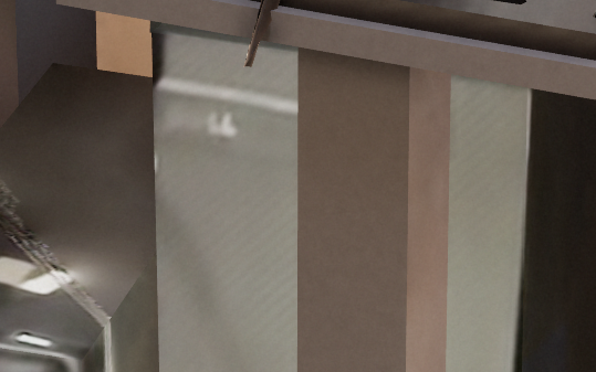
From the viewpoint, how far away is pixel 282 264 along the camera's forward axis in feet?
7.718

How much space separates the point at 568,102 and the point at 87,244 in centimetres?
32.1

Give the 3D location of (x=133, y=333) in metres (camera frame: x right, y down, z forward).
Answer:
(-0.079, 0.071, 2.503)

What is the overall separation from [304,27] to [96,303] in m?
0.693

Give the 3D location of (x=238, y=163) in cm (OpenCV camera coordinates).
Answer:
(-2.7, -1.0, 233.9)

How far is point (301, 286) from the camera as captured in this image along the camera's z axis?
73.61 inches

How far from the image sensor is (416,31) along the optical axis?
1787mm

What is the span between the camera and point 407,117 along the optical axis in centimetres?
182.2

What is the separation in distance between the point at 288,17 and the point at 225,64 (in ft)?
1.707

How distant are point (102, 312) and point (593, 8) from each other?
2.374 ft

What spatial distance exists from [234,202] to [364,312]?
1.606 ft

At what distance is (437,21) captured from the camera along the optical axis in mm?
1784

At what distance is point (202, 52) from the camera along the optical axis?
2322 millimetres

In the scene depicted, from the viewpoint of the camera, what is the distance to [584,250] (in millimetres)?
2370

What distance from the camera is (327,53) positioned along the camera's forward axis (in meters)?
1.823

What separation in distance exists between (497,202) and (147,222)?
1.022 feet

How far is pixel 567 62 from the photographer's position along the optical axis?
1.766 m

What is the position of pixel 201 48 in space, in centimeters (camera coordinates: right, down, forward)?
(-4.3, -6.2, 232.1)
